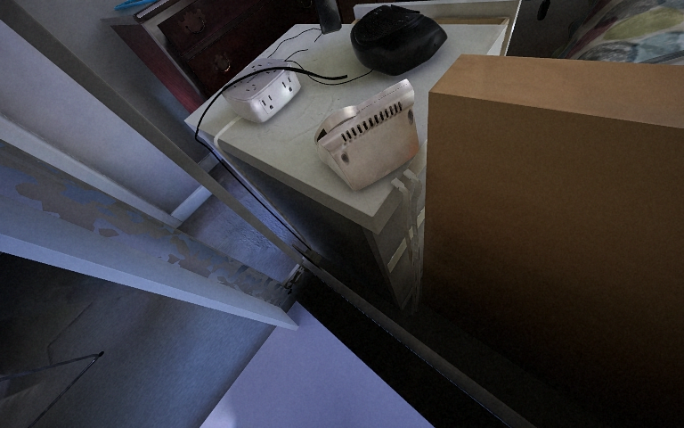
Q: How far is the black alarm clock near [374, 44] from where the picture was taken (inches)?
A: 12.6 in
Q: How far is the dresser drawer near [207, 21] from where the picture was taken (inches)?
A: 34.3 in
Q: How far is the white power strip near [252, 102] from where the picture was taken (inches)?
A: 13.6 in
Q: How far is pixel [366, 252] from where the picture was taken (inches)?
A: 15.7 in
